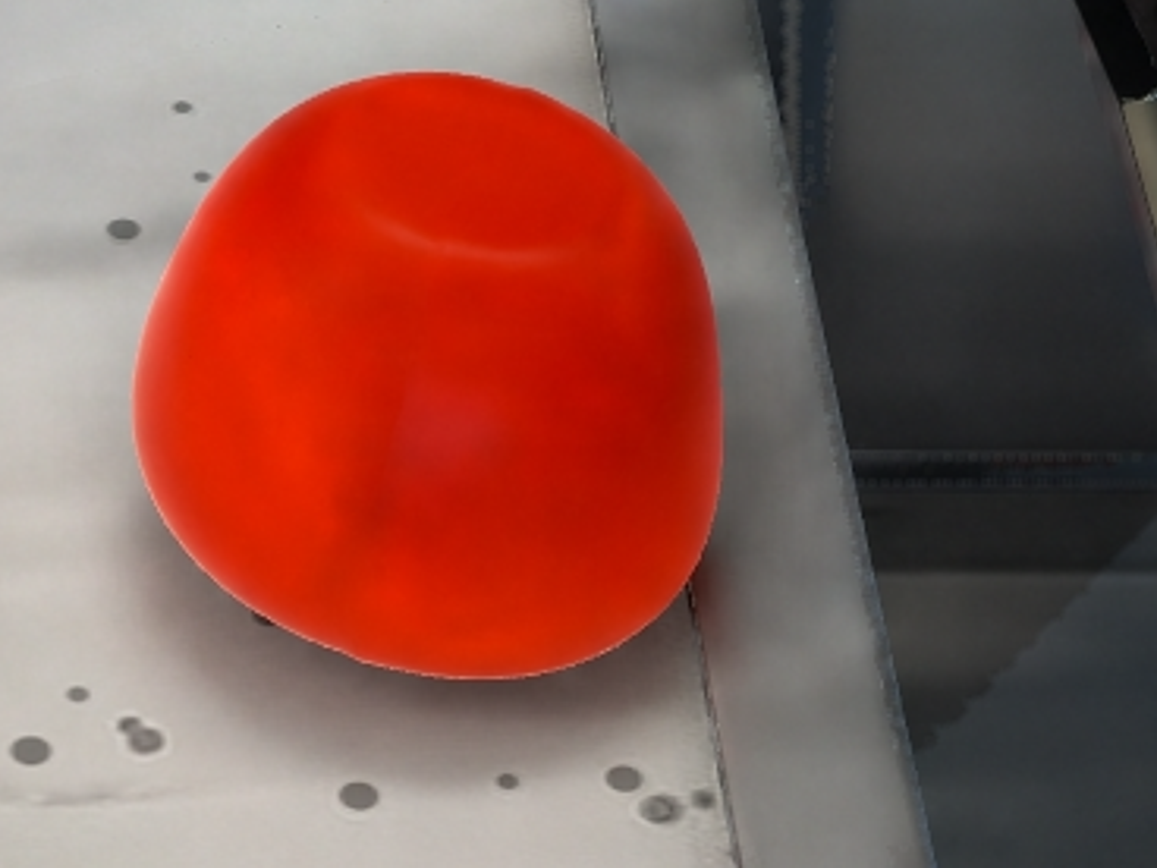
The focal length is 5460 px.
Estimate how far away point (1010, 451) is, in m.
0.549
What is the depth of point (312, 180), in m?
0.413
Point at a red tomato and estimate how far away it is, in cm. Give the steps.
Position in the image: (448, 290)
Edges: (427, 73), (427, 676)
Span in the image = 676 − 73 = 603 px
Physical span ≈ 4.6 cm
Depth = focal length × physical span / span in the image = 5460 × 4.6 / 603 = 41.7 cm
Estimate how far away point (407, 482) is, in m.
0.408
